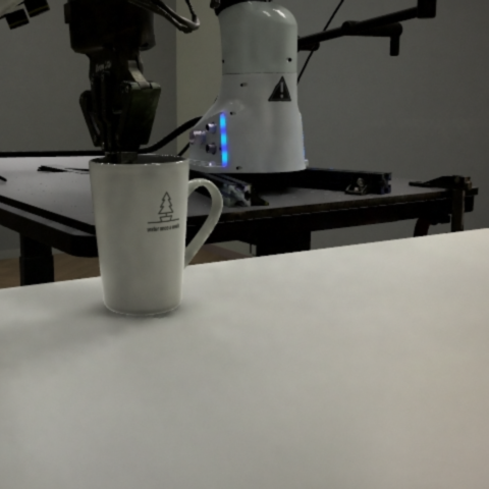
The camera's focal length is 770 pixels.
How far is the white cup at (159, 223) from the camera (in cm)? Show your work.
Physical size ≈ 14.1 cm
Opposite edges: (152, 155), (169, 310)
Size in the image = sqrt((169 - 152)^2 + (310 - 155)^2) = 156 px
Distance from the camera = focal length * physical size / size in the image = 770 * 14.1 / 156 = 69.6 cm
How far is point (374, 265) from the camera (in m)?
0.825
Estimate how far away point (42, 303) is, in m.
0.694
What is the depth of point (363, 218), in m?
1.071
